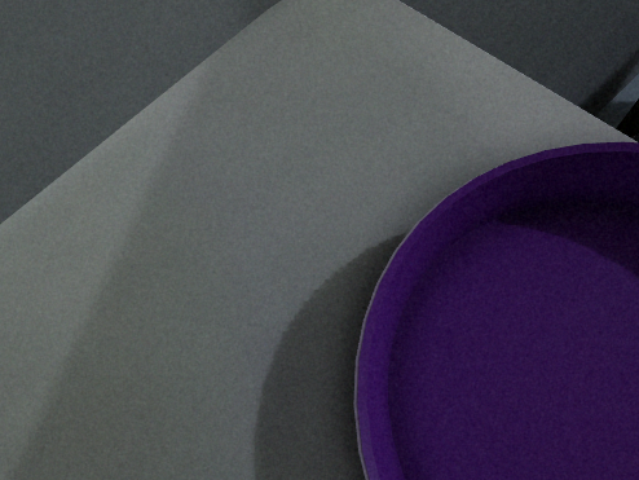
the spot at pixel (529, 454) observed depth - 8 centimeters
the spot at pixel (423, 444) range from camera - 8 centimeters
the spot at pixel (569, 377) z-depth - 8 centimeters
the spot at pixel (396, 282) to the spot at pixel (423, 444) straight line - 3 centimeters
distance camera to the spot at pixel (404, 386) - 9 centimeters
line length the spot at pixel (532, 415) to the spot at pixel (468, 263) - 3 centimeters
